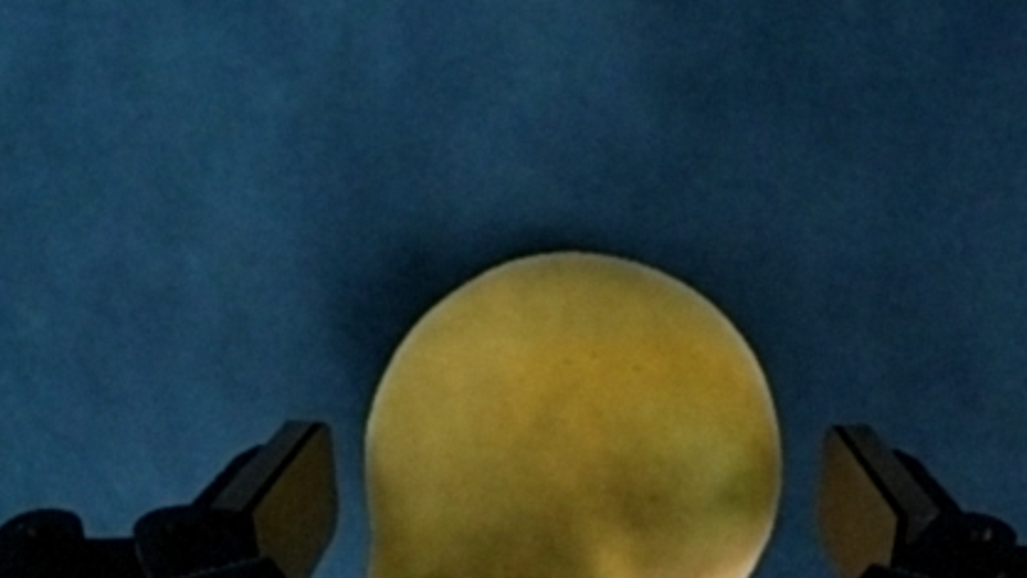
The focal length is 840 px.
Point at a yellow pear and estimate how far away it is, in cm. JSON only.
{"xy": [583, 401], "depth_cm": 11.5}
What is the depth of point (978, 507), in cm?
19.0
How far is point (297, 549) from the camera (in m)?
0.117
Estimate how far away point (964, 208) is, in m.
0.167
